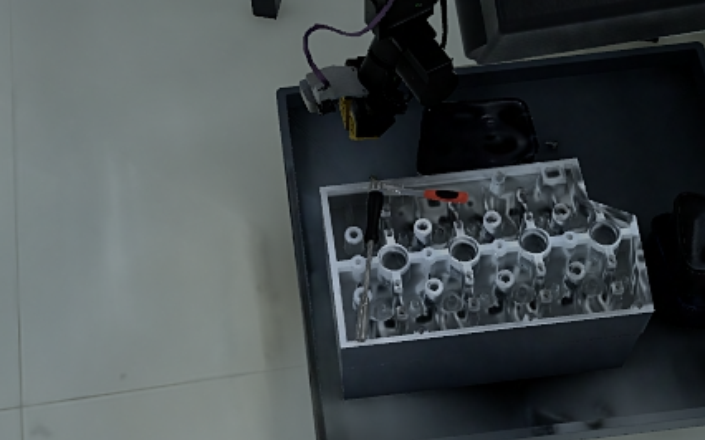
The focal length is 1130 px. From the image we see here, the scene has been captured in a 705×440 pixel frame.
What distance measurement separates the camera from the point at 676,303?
1.542 m

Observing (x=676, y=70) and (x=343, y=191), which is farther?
(x=676, y=70)

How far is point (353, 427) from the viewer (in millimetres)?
1513

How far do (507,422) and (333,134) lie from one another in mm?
509

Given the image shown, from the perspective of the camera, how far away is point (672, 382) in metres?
1.546

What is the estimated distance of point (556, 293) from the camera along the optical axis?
1.452 metres

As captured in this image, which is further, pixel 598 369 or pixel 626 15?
pixel 598 369

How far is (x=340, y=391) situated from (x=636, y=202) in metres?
0.520

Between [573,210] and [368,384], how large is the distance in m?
0.354

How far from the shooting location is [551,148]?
1.719 meters

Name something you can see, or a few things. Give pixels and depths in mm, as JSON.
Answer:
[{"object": "black cover", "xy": [699, 257], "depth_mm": 1472}]

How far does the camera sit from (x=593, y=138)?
1728 mm

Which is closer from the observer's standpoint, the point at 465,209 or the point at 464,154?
the point at 465,209

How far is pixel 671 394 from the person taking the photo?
153.8cm

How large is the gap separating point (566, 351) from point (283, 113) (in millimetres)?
550

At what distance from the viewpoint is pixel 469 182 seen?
1.495 metres

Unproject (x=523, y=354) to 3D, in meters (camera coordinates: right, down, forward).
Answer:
(0.219, 0.173, 1.466)

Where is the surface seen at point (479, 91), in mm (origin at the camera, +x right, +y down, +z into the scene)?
(196, -198, 1767)
